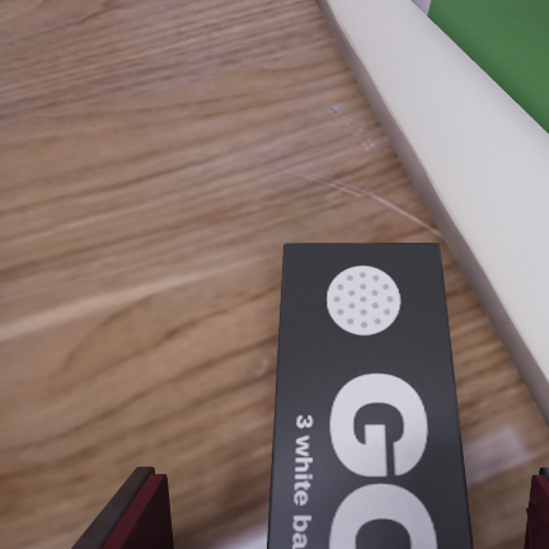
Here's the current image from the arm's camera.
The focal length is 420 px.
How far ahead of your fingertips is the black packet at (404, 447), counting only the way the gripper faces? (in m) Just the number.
0.006
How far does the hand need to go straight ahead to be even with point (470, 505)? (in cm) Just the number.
3.1
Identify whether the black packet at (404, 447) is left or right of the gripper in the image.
right
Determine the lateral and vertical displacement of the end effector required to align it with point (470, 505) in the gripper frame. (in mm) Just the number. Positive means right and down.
(36, 23)
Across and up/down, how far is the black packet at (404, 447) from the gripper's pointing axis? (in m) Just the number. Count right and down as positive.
(0.012, -0.012)
